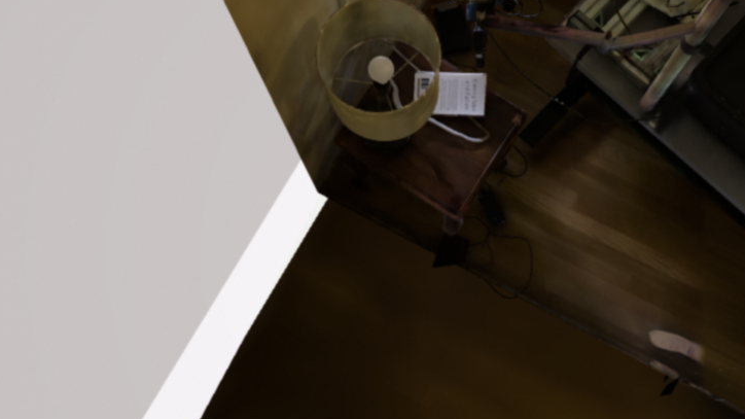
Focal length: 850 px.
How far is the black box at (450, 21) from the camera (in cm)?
306.7
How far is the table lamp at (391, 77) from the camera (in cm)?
195.3
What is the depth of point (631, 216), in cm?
287.7
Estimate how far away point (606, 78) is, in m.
2.085
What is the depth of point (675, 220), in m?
2.882
